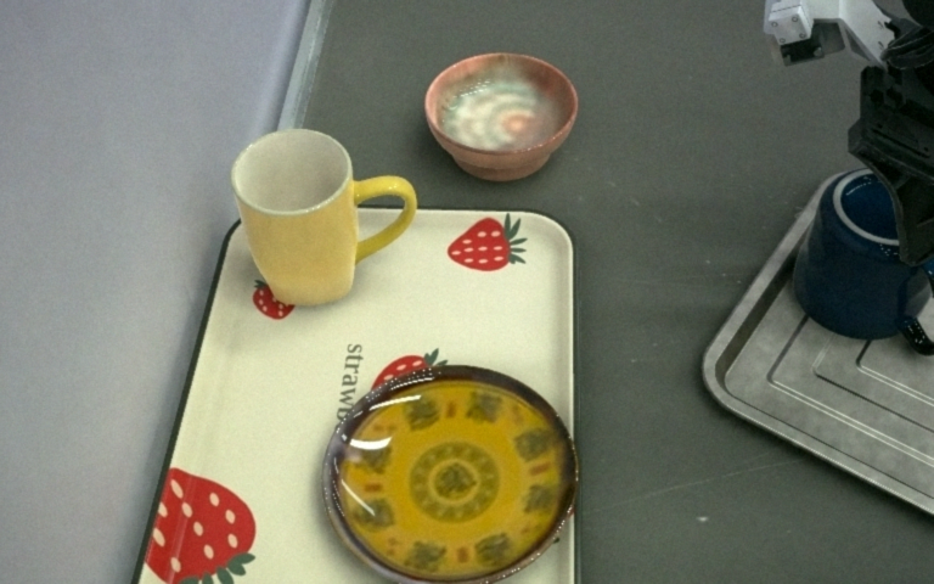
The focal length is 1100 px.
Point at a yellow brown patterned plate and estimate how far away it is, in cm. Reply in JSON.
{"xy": [437, 488], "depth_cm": 67.4}
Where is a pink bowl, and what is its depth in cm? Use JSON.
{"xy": [510, 117], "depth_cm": 87.2}
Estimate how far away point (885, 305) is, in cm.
71.8
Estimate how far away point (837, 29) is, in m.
0.611
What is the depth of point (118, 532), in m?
0.640
